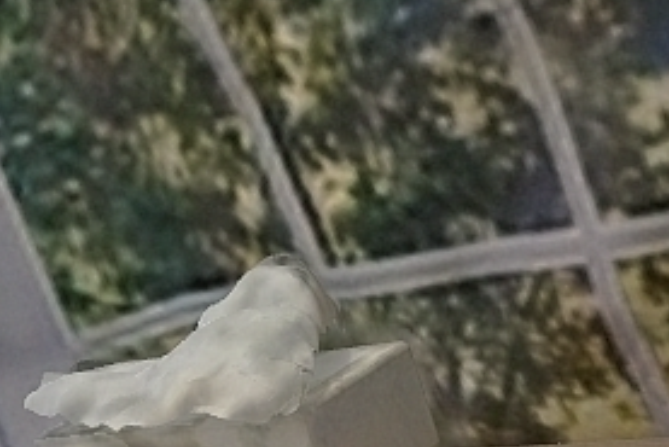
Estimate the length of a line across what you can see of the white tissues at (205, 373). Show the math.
Actual size ≈ 9.7 cm
Endpoints: (105, 425), (338, 304)
Apparent size = √((338 - 105)² + (425 - 304)²) = 263 px
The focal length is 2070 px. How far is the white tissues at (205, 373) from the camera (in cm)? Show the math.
Distance from the camera = focal length × actual size / apparent size = 2070 × 9.7 / 263 = 76.3 cm
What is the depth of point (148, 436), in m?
0.763
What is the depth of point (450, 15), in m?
0.691
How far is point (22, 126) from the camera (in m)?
0.846
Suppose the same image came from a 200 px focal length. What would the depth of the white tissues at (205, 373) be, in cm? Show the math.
Distance from the camera = focal length × actual size / apparent size = 200 × 9.7 / 263 = 7.4 cm
